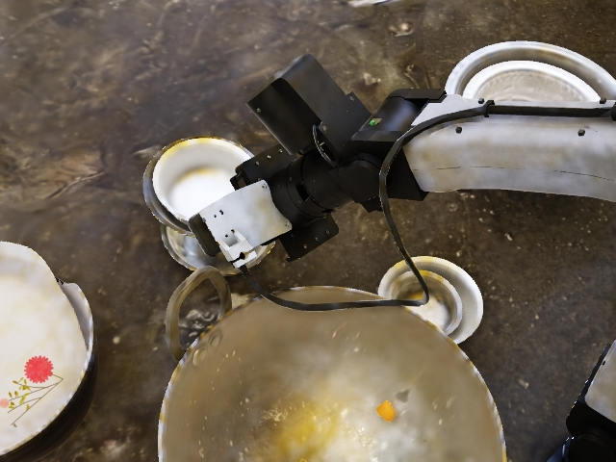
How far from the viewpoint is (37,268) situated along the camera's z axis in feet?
2.808

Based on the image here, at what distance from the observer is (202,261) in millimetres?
964

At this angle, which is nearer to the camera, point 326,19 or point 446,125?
point 446,125

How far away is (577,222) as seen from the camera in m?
1.023

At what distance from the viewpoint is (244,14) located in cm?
119.6

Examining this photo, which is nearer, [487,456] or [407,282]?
[487,456]

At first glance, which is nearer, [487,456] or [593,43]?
[487,456]

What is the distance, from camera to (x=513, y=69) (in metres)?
1.070

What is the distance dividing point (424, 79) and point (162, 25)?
35.8 centimetres

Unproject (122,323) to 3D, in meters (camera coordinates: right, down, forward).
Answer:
(-0.194, 0.097, 0.918)

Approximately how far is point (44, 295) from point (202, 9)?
1.686 feet

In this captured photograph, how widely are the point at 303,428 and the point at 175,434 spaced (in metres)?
0.147

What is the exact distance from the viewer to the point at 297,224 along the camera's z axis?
0.801 metres

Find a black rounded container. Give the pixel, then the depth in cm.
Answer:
(49, 441), 77.0 cm

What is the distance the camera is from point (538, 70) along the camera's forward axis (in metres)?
1.072

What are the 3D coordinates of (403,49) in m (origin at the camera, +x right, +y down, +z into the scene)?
(0.128, -0.243, 1.173)

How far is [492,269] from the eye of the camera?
0.980 m

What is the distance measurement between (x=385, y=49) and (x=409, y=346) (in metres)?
0.491
